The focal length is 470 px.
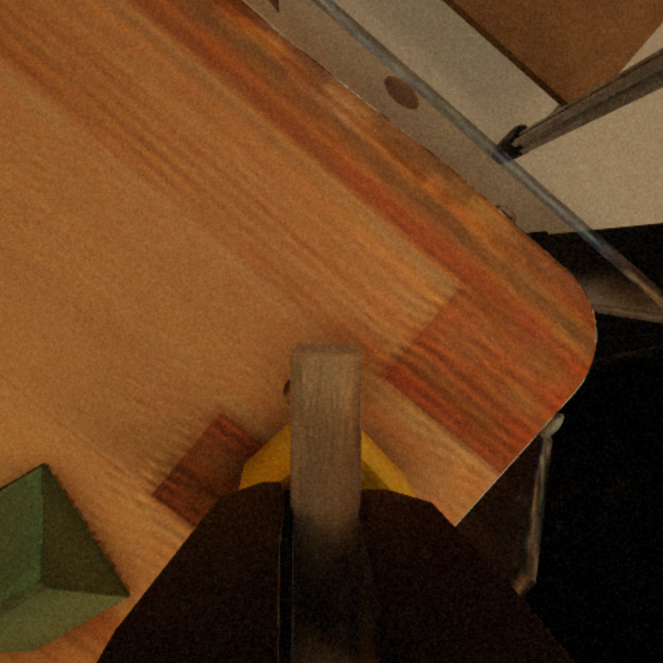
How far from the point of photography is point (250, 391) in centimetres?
11.7

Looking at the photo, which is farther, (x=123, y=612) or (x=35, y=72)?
(x=123, y=612)

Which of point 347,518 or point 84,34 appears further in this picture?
point 84,34

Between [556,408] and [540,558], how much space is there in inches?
7.72

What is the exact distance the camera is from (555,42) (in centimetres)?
45.5

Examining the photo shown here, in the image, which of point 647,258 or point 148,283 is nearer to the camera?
point 148,283

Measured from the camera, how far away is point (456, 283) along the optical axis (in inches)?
4.54

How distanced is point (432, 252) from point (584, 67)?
47.9 centimetres

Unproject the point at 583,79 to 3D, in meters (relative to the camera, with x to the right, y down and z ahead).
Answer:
(0.248, -0.250, 0.462)

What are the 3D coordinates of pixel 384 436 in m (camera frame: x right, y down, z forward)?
(0.013, 0.026, 0.120)

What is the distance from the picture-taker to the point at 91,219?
0.354ft

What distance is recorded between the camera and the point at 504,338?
0.387ft

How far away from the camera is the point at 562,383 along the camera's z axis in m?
0.121

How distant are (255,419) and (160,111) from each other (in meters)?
0.077

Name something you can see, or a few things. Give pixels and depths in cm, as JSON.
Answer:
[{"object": "green triangular block", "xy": [30, 556], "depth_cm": 10.3}]

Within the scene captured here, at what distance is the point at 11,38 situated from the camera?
0.101 meters

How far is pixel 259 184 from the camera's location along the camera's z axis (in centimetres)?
10.9

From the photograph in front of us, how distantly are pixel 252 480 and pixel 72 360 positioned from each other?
53 mm
